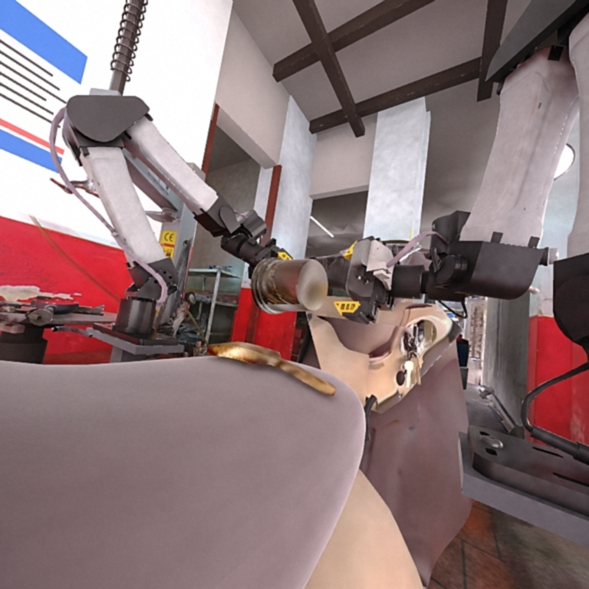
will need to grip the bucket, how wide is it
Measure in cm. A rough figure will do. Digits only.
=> 10
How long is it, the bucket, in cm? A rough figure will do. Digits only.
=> 16
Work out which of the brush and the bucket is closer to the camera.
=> brush
